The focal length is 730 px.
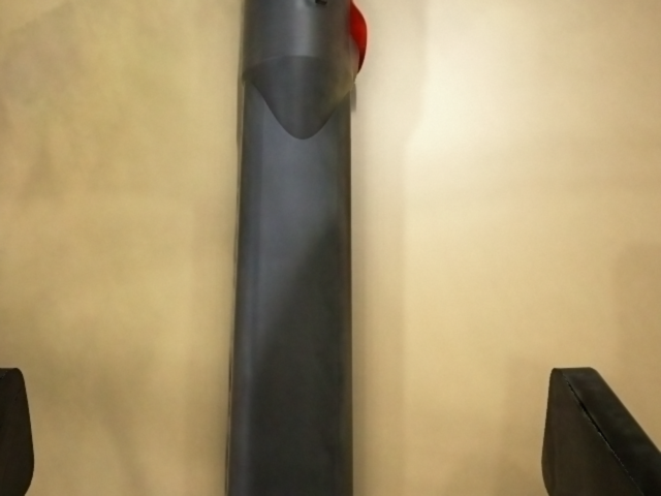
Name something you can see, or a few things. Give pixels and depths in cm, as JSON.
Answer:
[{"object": "dark grey tube", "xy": [287, 229], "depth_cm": 20.2}]

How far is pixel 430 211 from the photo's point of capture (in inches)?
9.06

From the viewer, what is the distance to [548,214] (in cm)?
23.0

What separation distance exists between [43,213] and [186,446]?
0.280 ft

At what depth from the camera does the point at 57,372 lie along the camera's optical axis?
0.215m

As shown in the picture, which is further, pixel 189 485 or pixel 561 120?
pixel 561 120

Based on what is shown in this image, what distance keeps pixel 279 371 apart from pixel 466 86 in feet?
0.379

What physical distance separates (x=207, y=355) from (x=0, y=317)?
0.063 m

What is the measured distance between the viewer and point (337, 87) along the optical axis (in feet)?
0.700

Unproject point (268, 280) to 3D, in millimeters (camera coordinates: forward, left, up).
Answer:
(198, 17, -9)

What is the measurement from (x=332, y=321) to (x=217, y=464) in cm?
5.3

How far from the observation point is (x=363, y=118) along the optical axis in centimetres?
23.9

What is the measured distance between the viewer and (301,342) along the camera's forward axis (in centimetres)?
19.5

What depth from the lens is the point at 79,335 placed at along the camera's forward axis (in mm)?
218

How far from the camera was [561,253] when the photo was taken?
227mm

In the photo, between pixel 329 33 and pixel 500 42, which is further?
pixel 500 42

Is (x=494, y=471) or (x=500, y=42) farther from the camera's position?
(x=500, y=42)

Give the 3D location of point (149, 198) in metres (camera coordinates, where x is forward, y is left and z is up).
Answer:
(0.230, 0.057, 0.015)
